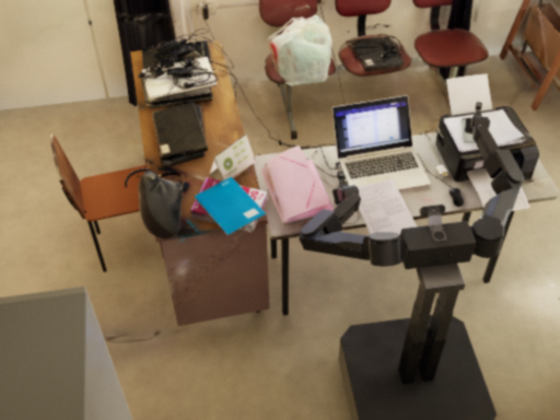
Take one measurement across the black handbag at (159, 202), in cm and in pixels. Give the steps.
Actual span ~ 31.2 cm
Endpoints: (155, 171), (164, 238)
Span in the image = sqrt((164 - 155)**2 + (238 - 171)**2) = 68 px
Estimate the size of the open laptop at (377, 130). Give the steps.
Actual span ~ 39.4 cm
Endpoints: (373, 100), (385, 180)
Span in the image = sqrt((385 - 373)**2 + (180 - 100)**2) = 81 px
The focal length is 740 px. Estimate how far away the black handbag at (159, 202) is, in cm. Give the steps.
Distance = focal length * actual span / span in the image = 740 * 31.2 / 68 = 339.5 cm
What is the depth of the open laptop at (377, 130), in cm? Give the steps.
Distance = focal length * actual span / span in the image = 740 * 39.4 / 81 = 360.0 cm
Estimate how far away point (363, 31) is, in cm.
483.0
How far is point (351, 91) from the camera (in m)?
5.061
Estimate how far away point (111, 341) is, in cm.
376.8
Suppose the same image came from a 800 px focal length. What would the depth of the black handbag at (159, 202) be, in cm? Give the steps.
Distance = focal length * actual span / span in the image = 800 * 31.2 / 68 = 367.1 cm
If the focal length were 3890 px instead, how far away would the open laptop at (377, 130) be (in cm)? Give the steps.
Distance = focal length * actual span / span in the image = 3890 * 39.4 / 81 = 1892.2 cm
